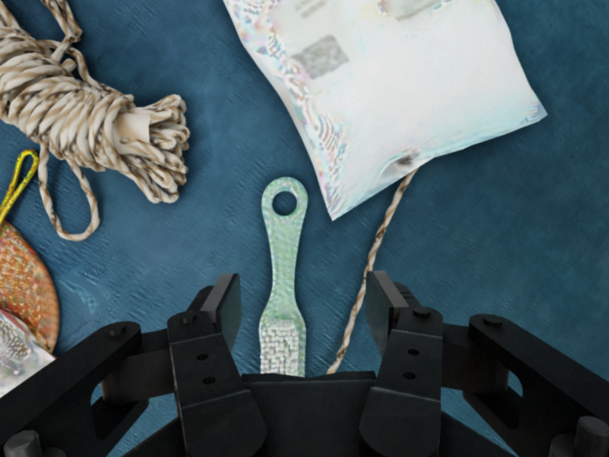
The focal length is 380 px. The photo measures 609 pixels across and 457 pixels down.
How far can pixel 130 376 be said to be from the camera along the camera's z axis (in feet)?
0.339

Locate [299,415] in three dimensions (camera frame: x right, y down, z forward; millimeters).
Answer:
(-1, 36, 74)

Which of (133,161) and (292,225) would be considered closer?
(133,161)

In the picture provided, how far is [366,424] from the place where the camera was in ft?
0.197

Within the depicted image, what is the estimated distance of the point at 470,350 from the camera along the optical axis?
105 millimetres

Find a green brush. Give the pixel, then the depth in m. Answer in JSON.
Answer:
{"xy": [278, 321], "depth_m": 0.259}

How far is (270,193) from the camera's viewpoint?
0.242 meters

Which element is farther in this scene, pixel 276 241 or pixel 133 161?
pixel 276 241

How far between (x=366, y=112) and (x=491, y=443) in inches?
6.47

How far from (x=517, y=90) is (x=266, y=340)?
0.699 feet

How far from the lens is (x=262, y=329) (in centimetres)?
26.1

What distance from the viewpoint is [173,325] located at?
108 mm

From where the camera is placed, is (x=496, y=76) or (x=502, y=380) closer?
(x=502, y=380)

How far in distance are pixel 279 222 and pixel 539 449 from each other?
18.3 cm

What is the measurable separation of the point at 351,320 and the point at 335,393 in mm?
190

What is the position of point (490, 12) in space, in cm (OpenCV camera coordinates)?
(9.6, -11.2, 19.7)

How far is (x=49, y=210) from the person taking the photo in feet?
0.790

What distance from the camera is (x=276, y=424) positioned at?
0.236 ft
